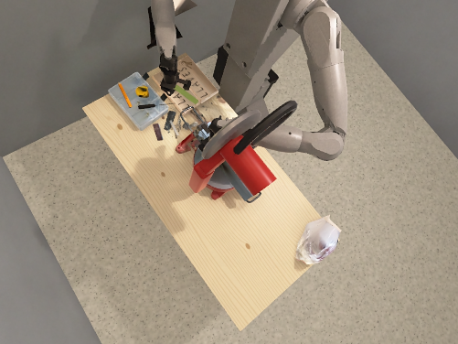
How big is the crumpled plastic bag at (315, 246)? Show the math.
Actual size ≈ 25.4 cm
Edges: (307, 264), (329, 218)
Size in pixels = √((329 - 307)² + (264 - 218)²) = 51 px
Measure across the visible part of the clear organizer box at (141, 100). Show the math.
Actual size ≈ 29.0 cm
Edges: (124, 79), (158, 119)
Size in pixels = √((158 - 124)² + (119 - 79)²) = 52 px
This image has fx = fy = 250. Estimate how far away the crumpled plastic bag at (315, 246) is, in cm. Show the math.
Depth = focal length · actual size / size in pixels = 250 · 25.4 / 51 = 124.5 cm
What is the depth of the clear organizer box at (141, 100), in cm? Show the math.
Depth = focal length · actual size / size in pixels = 250 · 29.0 / 52 = 139.4 cm
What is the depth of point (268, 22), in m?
0.913
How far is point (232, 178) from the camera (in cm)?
126.4
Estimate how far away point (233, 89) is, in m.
1.451
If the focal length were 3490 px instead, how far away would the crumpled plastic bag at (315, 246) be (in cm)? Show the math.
Depth = focal length · actual size / size in pixels = 3490 · 25.4 / 51 = 1738.2 cm
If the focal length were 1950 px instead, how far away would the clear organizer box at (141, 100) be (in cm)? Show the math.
Depth = focal length · actual size / size in pixels = 1950 · 29.0 / 52 = 1087.5 cm
